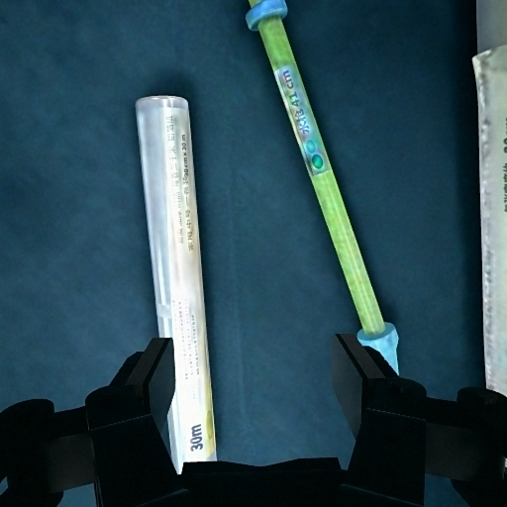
From the end effector fingertips to the shiny silvery roll at (198, 443) it is 0.222 meters.
In the left-right direction, pixel (491, 387) is displaced from the claw by 0.200 meters right.
To aim the arm at pixel (70, 183), jog it 0.144 meters left and 0.061 meters up.
Along the tool axis, pixel (491, 387) sits beyond the tool tip by 0.168 meters.
In this image, pixel (436, 49) sits on the gripper's right.
In the end effector's frame, pixel (436, 49)'s up/down displacement from the approach line is 0.163 meters up.
